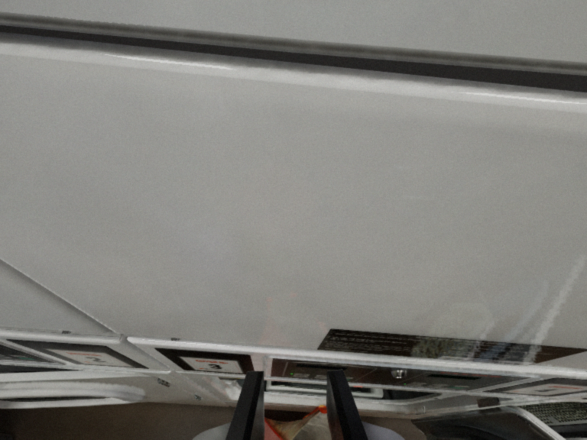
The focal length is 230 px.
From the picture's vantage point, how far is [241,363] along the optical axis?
1.072 ft

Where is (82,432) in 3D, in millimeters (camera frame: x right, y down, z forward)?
(-899, 905, 988)

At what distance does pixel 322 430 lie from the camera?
84.9 cm

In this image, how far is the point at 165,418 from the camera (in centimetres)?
103.6

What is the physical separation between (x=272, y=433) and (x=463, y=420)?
0.611 m

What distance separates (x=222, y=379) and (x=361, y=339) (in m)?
0.491

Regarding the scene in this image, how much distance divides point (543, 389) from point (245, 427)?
523 mm

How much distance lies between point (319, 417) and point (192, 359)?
769mm

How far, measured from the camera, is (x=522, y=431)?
45.1 centimetres

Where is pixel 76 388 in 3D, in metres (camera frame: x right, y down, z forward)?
(-0.456, 0.353, 0.488)

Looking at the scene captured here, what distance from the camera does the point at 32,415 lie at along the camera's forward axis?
1013 mm

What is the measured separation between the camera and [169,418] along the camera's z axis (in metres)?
1.037

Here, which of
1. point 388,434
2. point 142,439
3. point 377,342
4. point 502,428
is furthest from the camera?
point 142,439

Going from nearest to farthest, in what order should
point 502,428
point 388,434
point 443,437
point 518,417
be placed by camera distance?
point 388,434 → point 518,417 → point 502,428 → point 443,437

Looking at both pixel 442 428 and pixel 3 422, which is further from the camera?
pixel 3 422

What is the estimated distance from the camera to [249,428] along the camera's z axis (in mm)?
70

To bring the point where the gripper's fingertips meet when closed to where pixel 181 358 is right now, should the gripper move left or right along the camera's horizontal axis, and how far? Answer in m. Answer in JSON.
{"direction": "left", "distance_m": 0.155}

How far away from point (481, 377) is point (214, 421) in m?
1.175

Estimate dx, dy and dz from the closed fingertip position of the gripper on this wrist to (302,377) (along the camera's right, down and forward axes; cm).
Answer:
(1.3, 18.4, 28.1)

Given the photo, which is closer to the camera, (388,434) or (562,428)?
(388,434)

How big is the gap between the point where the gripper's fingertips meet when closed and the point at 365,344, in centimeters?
15.1

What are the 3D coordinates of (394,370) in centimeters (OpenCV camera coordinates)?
(13.2, 19.7, 30.6)

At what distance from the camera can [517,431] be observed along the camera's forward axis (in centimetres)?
46.0

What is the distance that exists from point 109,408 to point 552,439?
1.506 metres

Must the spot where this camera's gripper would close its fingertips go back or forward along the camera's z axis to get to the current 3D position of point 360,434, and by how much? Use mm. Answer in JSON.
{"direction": "back", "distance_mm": 32}

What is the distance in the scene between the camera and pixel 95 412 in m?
1.034

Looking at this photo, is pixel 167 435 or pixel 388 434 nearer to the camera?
pixel 388 434
